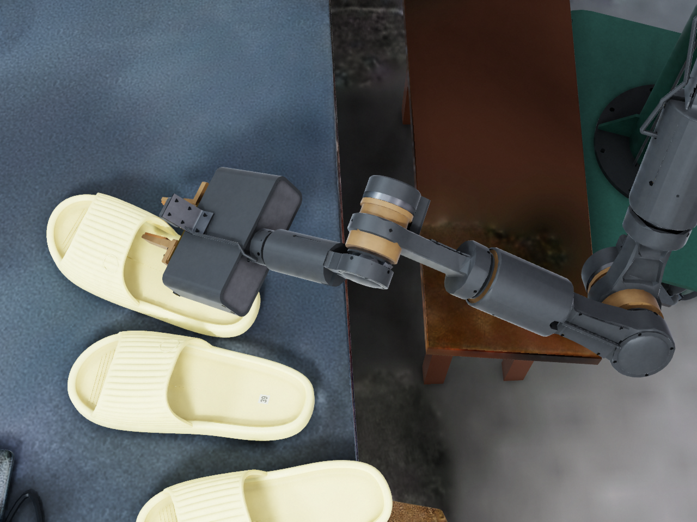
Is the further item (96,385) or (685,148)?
(96,385)

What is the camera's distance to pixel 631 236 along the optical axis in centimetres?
107.7

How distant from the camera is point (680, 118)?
3.256 ft

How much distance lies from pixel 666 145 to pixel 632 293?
0.17 meters

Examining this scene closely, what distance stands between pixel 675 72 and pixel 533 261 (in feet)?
1.21

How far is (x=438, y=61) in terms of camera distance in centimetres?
174.1

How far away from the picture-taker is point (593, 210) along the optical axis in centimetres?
185.0

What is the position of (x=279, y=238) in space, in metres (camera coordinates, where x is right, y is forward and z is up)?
(-0.067, 1.043, 0.021)

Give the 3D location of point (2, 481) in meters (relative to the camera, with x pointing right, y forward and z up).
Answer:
(-0.348, 1.089, -0.222)

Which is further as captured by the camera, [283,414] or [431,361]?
[431,361]

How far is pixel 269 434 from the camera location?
3.617 ft

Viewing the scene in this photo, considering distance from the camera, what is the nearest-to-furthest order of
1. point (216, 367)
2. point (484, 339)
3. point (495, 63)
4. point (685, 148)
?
point (685, 148) < point (216, 367) < point (484, 339) < point (495, 63)

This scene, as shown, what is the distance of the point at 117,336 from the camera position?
113.9 cm

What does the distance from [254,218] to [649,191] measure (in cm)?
38.4

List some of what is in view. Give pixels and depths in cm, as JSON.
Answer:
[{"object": "black cable", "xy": [34, 498], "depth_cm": 109.6}]

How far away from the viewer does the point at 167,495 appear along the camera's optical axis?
107.8cm

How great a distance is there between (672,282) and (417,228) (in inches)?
36.28

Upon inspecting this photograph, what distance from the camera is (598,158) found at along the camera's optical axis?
1.88 m
